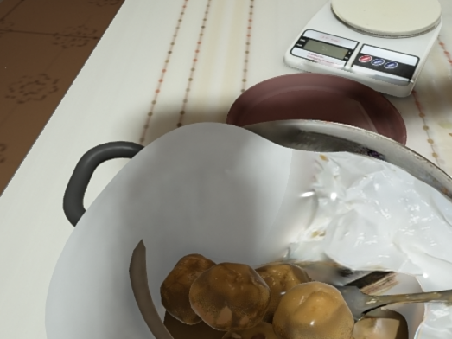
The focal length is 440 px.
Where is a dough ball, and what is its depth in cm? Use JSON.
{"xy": [315, 316], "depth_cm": 23.3}
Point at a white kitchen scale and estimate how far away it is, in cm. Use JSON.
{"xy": [381, 33], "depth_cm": 54.9}
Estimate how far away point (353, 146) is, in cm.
33.2
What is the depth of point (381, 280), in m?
0.27
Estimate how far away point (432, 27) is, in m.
0.57
